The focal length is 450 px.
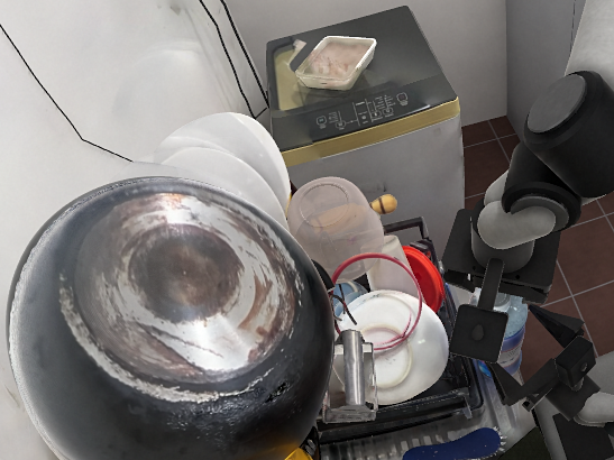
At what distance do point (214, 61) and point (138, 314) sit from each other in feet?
3.863

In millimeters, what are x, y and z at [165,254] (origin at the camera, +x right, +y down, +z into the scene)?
(-109, 19, 333)

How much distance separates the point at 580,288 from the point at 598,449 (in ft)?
2.224

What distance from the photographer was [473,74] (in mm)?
1875

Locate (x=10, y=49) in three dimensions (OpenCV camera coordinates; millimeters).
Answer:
(-409, -220, 479)

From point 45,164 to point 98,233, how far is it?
29.9 centimetres

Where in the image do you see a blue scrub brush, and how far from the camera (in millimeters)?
(480, 444), 590 millimeters

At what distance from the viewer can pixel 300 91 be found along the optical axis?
123.6 cm

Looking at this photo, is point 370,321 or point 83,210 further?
point 370,321

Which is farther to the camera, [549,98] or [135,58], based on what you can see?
[135,58]

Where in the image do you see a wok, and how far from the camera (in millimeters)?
(162, 319), 295 millimeters

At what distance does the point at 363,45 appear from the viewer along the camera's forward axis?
119.8 cm

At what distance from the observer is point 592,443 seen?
3.438 ft

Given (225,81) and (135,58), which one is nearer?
(135,58)

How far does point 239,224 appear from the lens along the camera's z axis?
385mm

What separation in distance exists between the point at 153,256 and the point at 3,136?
31.9 centimetres

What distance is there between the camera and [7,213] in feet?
1.476

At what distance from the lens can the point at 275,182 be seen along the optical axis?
0.551 metres

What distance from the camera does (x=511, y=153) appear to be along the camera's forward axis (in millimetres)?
1951
